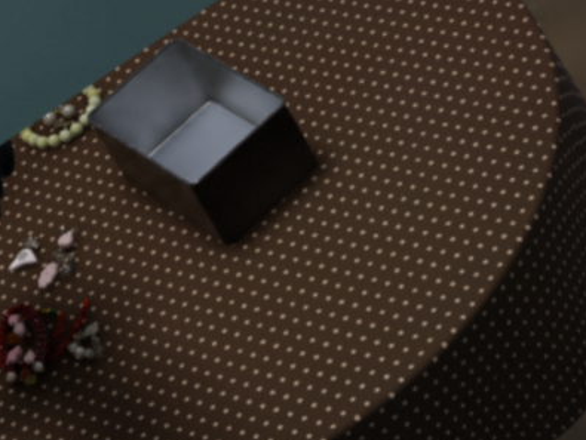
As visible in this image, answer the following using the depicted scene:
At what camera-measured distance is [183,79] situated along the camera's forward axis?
2105 millimetres

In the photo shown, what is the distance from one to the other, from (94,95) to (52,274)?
19.0cm

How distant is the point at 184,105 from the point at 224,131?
0.140 feet

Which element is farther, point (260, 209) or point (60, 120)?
point (60, 120)

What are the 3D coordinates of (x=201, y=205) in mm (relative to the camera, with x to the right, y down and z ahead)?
(-67, -11, 1977)

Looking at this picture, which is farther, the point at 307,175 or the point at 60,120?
the point at 60,120

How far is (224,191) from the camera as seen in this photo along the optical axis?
1.98m

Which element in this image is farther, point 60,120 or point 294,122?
point 60,120

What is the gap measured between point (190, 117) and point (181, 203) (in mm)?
125

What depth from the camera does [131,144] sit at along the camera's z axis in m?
2.10

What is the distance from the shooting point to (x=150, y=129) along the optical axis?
210.4 cm

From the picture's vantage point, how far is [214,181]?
1.97 metres

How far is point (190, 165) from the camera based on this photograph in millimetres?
2084

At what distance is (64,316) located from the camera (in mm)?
2021

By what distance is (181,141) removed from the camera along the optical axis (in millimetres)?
2108

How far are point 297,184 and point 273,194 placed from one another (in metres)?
0.02

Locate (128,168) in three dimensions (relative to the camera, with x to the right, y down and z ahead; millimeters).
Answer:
(-125, -39, 2068)
